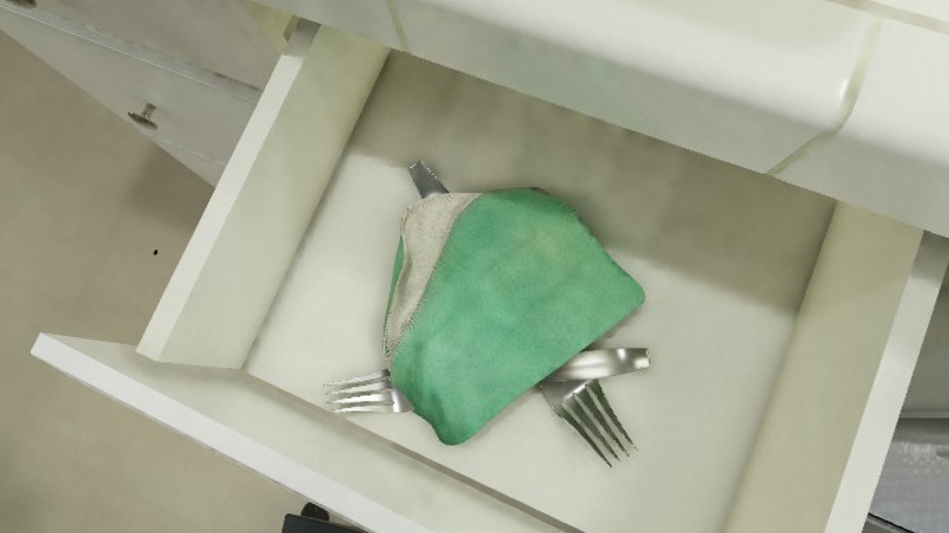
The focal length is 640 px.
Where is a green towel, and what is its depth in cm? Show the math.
Location: (503, 325)
Endpoints: (386, 363), (579, 214)
Span in pixels = sqrt((579 - 386)^2 + (363 - 214)^2) = 244 px
Actual span: about 13.9 cm
Distance = focal length * actual span / span in pixels = 640 * 13.9 / 244 = 36.5 cm
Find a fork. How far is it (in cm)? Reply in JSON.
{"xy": [552, 392], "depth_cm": 35.9}
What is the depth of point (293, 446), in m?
0.28
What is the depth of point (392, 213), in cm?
39.6
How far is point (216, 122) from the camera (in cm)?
59.7
